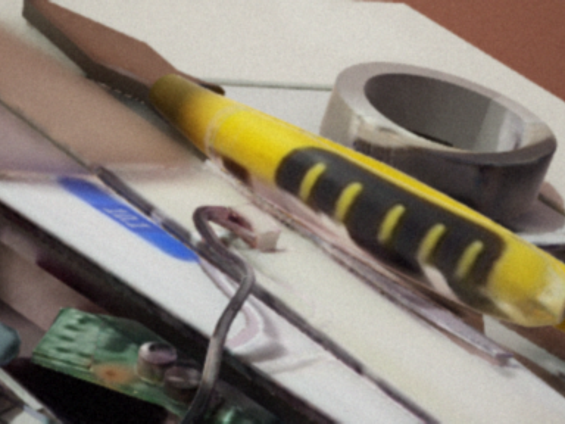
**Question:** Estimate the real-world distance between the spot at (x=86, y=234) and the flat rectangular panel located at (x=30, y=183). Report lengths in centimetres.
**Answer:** My estimate is 2.4 cm.

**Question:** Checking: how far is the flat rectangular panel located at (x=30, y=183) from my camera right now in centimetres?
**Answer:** The flat rectangular panel located at (x=30, y=183) sits about 46.0 cm away.

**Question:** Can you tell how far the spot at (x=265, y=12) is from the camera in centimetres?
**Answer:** It's 60.9 cm away.

